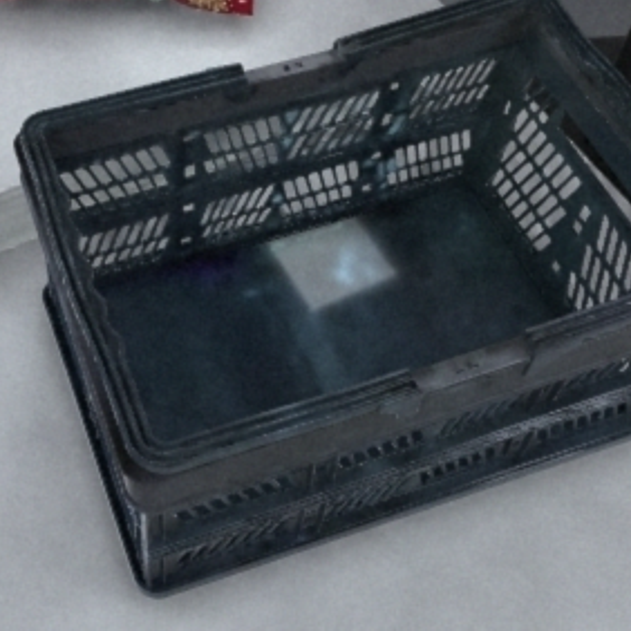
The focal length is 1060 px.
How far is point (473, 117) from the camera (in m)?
0.645
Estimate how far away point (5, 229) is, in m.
0.673
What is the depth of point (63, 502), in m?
0.575
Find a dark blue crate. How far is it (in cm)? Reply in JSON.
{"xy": [381, 406], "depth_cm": 42.9}
